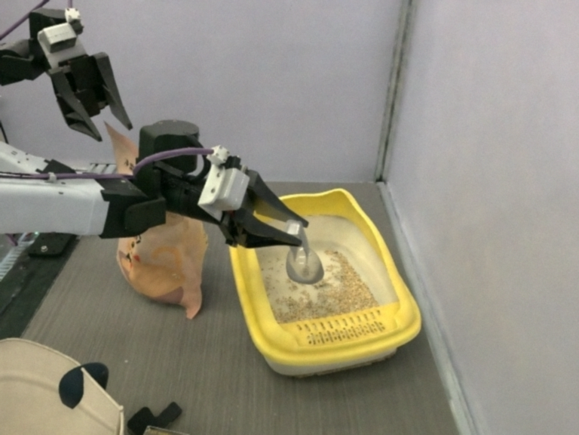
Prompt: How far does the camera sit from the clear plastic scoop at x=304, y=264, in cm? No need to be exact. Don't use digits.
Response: Seventy centimetres

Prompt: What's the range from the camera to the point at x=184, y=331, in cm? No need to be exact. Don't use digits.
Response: Seventy-nine centimetres

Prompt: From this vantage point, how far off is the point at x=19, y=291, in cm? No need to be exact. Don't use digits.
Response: Eighty-five centimetres

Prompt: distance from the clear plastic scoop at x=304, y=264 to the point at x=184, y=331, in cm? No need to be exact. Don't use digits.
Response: Twenty-six centimetres

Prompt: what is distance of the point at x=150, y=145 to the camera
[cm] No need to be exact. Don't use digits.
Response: Fifty-four centimetres

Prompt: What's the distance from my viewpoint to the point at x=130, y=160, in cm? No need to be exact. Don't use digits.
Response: Seventy-nine centimetres

